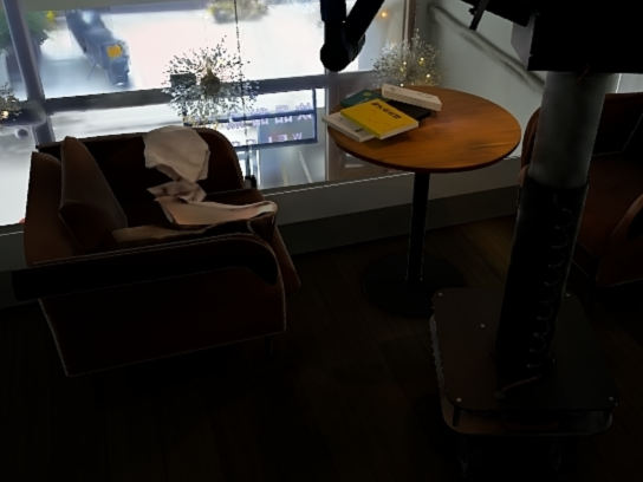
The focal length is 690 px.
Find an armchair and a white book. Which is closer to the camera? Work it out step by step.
Armchair: at (207, 311), depth ≈ 214.5 cm
White book: at (415, 96), depth ≈ 255.0 cm
Depths: 214.5 < 255.0
Closer: armchair
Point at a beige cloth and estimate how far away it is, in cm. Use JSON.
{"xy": [175, 150], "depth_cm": 244.3}
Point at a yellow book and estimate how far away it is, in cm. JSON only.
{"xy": [387, 121], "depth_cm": 238.3}
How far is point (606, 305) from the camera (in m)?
2.872
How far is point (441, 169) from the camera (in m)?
2.240
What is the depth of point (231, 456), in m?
2.150
